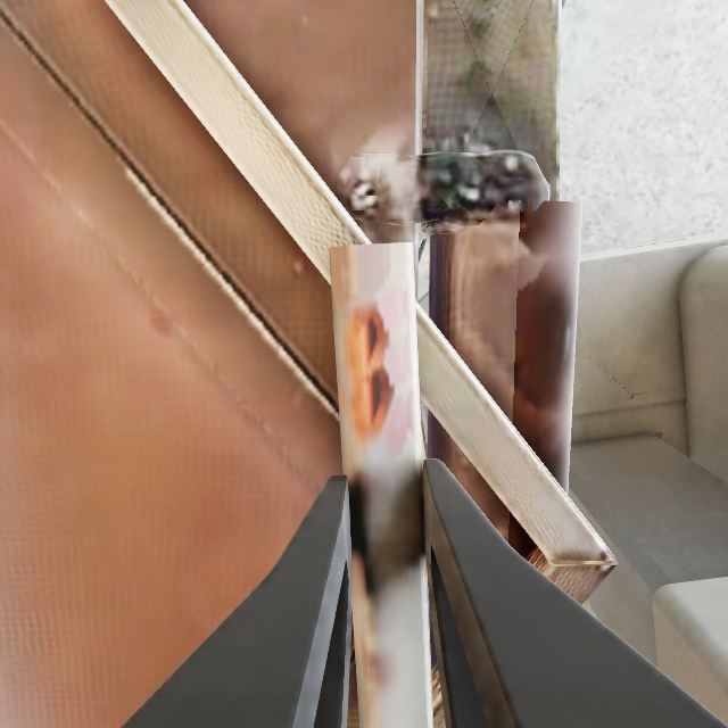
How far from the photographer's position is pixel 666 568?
40.2 cm

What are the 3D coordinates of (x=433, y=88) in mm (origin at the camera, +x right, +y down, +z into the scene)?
(16, -61, 138)

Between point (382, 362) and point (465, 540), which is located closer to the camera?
point (465, 540)

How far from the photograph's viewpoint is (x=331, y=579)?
0.08 meters

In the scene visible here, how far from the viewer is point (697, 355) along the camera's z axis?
0.61 metres

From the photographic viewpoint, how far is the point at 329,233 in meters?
0.13

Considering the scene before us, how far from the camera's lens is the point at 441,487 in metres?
0.10

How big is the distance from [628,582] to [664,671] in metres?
0.10

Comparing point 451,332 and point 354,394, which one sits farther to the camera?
point 451,332

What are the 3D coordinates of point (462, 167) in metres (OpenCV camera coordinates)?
(0.022, -0.043, 0.137)

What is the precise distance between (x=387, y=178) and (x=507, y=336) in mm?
45

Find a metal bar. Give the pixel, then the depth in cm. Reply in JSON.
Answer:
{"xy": [390, 447], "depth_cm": 10.8}

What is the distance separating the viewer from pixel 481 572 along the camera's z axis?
0.07m

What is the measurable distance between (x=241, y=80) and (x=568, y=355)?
0.10 metres

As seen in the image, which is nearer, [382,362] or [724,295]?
[382,362]

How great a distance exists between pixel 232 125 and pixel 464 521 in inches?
3.53

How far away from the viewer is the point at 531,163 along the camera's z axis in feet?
0.45

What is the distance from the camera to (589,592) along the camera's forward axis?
13.9 cm
